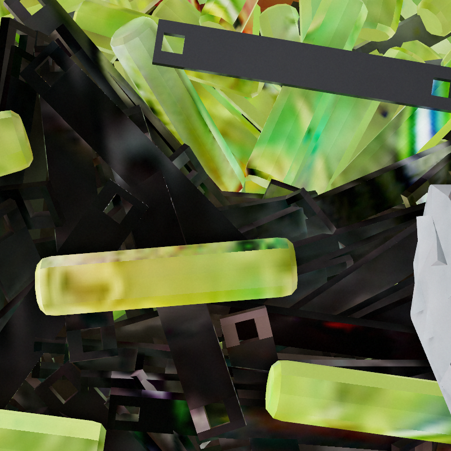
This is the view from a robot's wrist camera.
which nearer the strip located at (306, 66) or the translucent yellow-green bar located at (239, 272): The translucent yellow-green bar
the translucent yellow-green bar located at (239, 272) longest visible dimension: 38 millimetres
